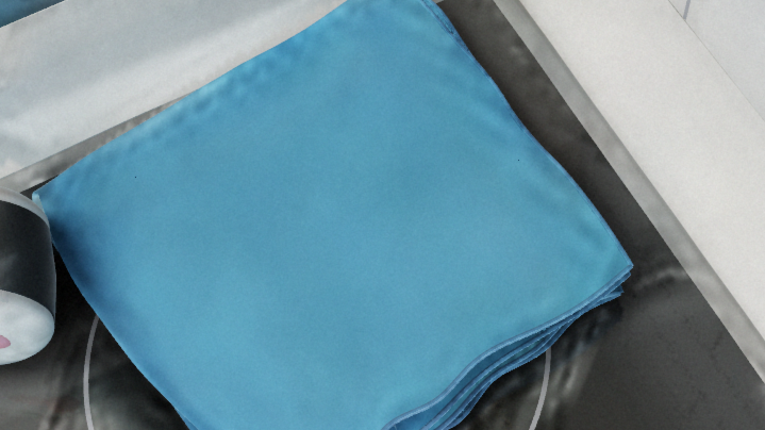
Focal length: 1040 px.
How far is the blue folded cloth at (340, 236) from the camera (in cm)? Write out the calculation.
True size ≈ 10.7 cm
Opposite edges: (148, 379), (512, 110)
Apparent size = √((512 − 148)² + (379 − 110)²) = 453 px
Depth = focal length × true size / apparent size = 1040 × 10.7 / 453 = 24.6 cm
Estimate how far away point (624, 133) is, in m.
0.267
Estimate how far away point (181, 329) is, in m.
0.233
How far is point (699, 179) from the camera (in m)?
0.261
